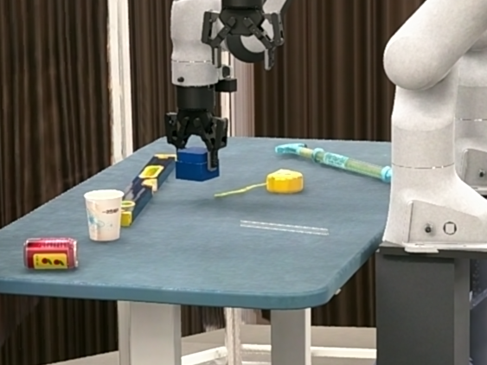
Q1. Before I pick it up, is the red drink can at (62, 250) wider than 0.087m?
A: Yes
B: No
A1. B

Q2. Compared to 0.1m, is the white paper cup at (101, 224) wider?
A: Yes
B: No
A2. B

